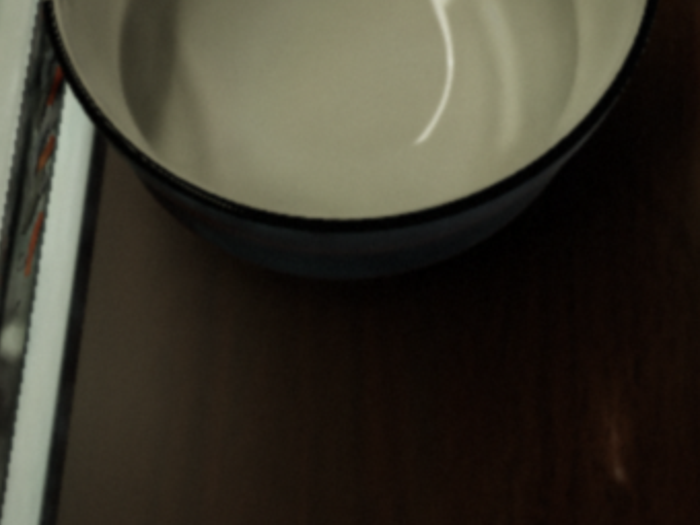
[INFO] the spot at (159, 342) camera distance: 24 centimeters
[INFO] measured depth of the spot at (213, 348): 24 centimeters
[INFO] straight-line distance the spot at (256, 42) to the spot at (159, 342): 7 centimeters
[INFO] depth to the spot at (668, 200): 25 centimeters
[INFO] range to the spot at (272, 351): 24 centimeters
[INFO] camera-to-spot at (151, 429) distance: 23 centimeters
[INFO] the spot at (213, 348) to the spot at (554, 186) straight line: 9 centimeters
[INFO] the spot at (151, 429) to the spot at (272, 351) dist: 3 centimeters
